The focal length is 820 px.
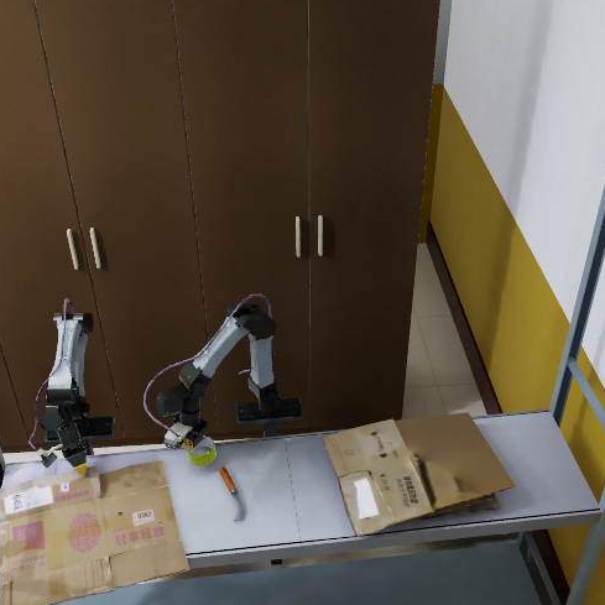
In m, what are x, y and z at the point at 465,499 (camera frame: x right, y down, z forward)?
(0.447, 0.539, 2.281)

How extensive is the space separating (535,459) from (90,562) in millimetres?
1312

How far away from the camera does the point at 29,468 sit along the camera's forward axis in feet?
8.078

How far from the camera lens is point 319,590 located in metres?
2.913

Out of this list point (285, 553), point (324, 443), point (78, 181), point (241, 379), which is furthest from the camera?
point (241, 379)

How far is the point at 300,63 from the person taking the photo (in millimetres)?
2543

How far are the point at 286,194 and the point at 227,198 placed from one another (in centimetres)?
20.5

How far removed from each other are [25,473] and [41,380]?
87.2 cm

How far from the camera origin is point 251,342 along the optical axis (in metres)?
2.415

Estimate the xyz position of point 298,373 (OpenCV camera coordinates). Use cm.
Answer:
(-1.6, 28.7, 335.5)

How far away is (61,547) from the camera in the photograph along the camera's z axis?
2.231 m

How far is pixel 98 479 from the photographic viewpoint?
2.376m

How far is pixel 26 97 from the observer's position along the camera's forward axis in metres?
2.533

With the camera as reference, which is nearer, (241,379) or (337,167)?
(337,167)

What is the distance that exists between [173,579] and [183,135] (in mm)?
1628

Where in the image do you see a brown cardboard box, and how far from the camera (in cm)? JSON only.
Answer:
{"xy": [69, 544], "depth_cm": 223.6}

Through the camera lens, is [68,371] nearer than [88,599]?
Yes

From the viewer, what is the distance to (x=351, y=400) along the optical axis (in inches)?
136.85
